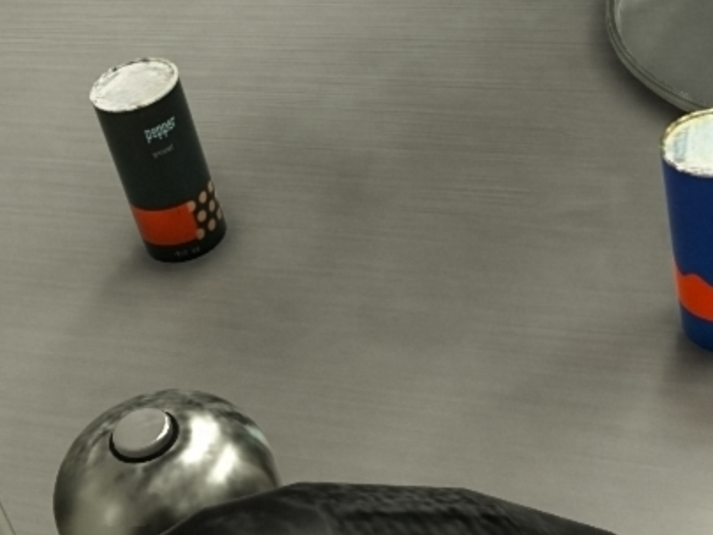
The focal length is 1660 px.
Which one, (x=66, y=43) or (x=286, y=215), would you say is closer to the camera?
(x=286, y=215)

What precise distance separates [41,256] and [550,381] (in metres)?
0.27

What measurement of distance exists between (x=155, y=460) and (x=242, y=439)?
0.77 inches

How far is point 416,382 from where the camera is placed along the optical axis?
0.67 metres

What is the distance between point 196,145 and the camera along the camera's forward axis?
738mm

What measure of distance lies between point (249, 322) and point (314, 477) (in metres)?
0.10

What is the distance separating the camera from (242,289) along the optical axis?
2.422 feet

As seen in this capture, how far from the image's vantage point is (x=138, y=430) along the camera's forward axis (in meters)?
0.35

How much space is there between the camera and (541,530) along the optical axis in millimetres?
227

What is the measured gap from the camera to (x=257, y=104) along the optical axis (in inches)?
33.54

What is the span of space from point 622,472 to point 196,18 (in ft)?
1.41

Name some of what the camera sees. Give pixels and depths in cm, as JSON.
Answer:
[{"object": "small black shaker", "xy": [166, 162], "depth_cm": 72.7}]

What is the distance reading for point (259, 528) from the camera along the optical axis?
21.0cm

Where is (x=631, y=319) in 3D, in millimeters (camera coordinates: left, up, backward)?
(-110, -21, -673)

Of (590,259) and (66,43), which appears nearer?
(590,259)

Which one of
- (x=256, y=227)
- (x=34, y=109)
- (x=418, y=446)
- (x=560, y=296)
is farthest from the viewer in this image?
(x=34, y=109)

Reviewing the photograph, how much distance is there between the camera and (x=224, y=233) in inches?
30.29

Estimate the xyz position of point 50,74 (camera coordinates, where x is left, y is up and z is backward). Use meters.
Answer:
(0.171, 0.108, -0.921)
